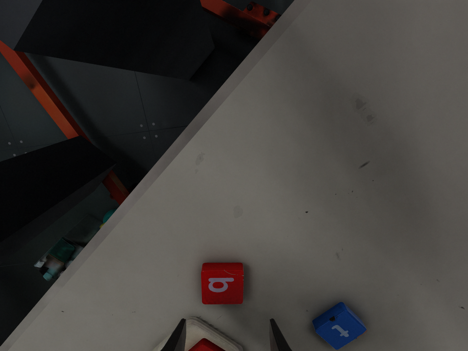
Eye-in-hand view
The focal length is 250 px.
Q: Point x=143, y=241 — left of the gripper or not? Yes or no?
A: yes
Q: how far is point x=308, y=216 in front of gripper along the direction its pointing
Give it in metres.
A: Only counting the approach direction, point x=308, y=216 is forward of the fingertip plane by 0.019 m.
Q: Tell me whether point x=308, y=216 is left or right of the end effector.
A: To center on point x=308, y=216, the arm must translate right.
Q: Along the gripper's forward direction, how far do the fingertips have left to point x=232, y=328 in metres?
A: The forward distance from the fingertips along the gripper's pointing direction to point x=232, y=328 is 0.049 m.
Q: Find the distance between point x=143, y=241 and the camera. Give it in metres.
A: From the viewpoint of this photo, point x=143, y=241 is 0.186 m away.
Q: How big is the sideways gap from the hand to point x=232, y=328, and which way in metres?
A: Seen from the wrist camera, point x=232, y=328 is offset from the fingertips by 0.003 m right.
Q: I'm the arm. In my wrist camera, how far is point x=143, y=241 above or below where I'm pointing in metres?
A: The TCP, moving up or down in the tool frame to center on point x=143, y=241, needs to go 0.049 m up.
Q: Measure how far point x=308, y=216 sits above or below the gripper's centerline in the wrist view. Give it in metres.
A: In the gripper frame, the vertical correction needed to align with point x=308, y=216 is 0.068 m up.
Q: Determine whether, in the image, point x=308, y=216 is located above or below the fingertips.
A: In the image, point x=308, y=216 is above the fingertips.
